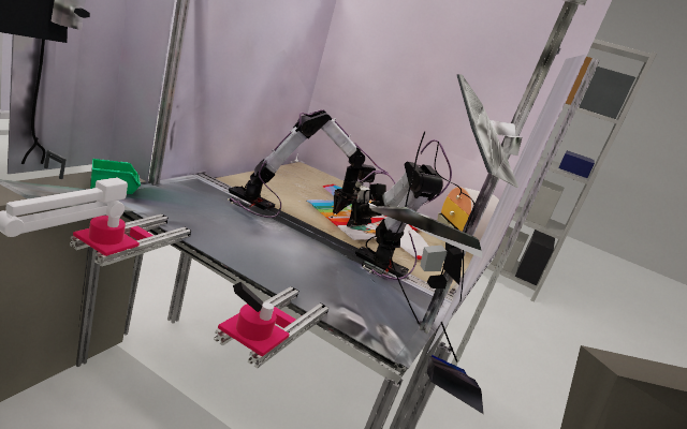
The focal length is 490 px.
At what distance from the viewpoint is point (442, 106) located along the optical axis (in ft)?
7.77

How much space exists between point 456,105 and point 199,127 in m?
1.19

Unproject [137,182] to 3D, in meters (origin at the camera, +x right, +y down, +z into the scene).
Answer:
(-0.723, -0.111, 1.724)

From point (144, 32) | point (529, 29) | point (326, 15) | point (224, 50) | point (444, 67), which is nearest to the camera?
point (144, 32)

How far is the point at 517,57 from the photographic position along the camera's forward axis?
217.8 cm

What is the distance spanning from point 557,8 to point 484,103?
1.581ft

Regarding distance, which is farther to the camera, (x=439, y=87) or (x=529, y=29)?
(x=439, y=87)

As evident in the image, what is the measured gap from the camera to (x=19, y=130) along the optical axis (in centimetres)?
161.0

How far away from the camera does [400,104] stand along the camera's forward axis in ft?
8.07

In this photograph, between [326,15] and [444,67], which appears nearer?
[444,67]

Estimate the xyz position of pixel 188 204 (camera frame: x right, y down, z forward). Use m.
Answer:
(-0.569, -0.037, 1.798)

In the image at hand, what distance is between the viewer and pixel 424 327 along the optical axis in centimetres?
145.0

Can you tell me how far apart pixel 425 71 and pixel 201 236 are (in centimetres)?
138.8

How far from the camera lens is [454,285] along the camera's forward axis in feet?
6.13

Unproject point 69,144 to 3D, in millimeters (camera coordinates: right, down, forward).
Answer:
(-999, -256, 1785)

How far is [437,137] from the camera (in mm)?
2411

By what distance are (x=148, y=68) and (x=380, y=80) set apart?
1.15 metres

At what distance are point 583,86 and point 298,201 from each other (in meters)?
1.31

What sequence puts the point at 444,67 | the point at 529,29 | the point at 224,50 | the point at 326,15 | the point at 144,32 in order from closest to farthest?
the point at 144,32 → the point at 224,50 → the point at 529,29 → the point at 444,67 → the point at 326,15

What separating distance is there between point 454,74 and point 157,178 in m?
1.41

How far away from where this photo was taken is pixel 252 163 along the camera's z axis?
2.44 m

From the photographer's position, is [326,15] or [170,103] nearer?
[170,103]

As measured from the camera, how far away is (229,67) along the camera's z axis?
200.4cm
